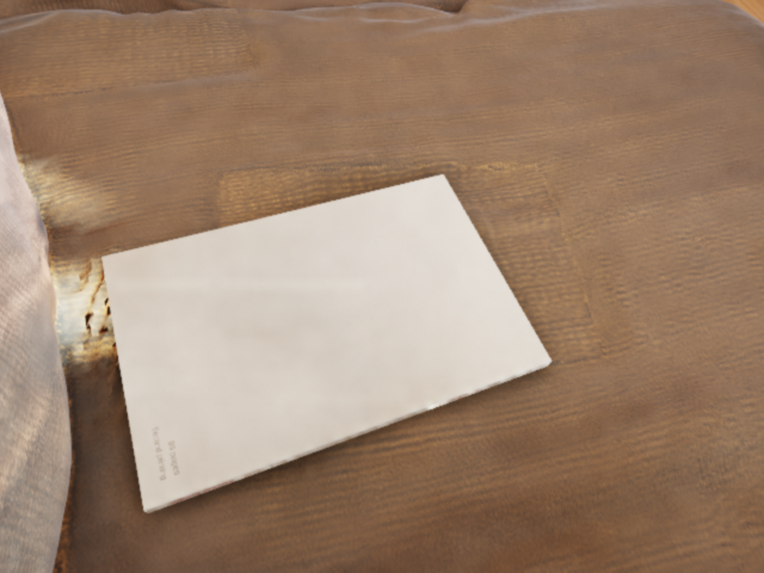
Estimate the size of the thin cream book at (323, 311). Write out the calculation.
Real size ~ 18.6 cm
Edges: (123, 386), (488, 251)
Size in pixels = sqrt((488 - 123)**2 + (386 - 251)**2) = 389 px
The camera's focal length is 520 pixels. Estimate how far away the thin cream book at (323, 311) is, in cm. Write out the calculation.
Depth = focal length * real size / size in pixels = 520 * 18.6 / 389 = 24.9 cm
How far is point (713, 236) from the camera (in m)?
0.297
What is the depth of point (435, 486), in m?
0.213
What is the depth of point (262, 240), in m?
0.265
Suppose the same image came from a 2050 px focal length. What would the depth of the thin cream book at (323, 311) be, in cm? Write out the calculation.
Depth = focal length * real size / size in pixels = 2050 * 18.6 / 389 = 98.0 cm
